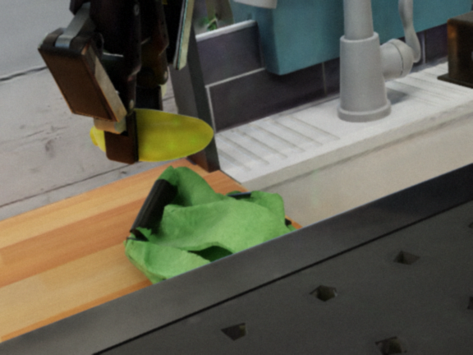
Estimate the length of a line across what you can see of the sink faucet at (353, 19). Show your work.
True size: about 2.4 cm
Edges: (344, 20), (371, 19)
Size in the image = sqrt((371 - 344)^2 + (20 - 19)^2) = 27 px
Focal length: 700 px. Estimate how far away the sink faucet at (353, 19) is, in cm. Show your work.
Depth = focal length * true size / size in the image = 700 * 2.4 / 27 = 62.2 cm
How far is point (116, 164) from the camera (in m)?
0.634
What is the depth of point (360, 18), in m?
0.626
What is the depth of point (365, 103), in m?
0.650
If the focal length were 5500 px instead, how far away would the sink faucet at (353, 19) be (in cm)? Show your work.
Depth = focal length * true size / size in the image = 5500 * 2.4 / 27 = 488.9 cm
